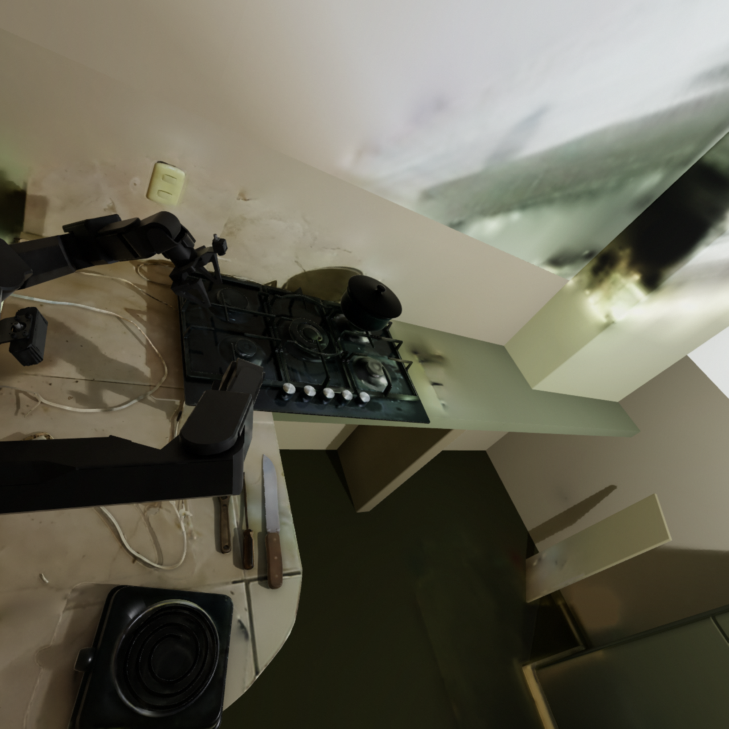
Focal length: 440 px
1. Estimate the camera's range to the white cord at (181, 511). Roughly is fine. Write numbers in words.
ninety-one centimetres
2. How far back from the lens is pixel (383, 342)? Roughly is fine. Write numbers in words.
one hundred seventy-one centimetres
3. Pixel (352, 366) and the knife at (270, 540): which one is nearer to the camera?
the knife at (270, 540)
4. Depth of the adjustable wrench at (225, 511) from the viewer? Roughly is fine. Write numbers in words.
ninety-nine centimetres
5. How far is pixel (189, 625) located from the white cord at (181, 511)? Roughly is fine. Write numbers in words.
twenty-one centimetres
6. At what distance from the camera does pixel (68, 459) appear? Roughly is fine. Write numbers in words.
fifty-eight centimetres
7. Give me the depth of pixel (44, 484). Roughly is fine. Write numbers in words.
fifty-seven centimetres
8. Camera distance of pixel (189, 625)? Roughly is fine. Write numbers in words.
seventy-eight centimetres
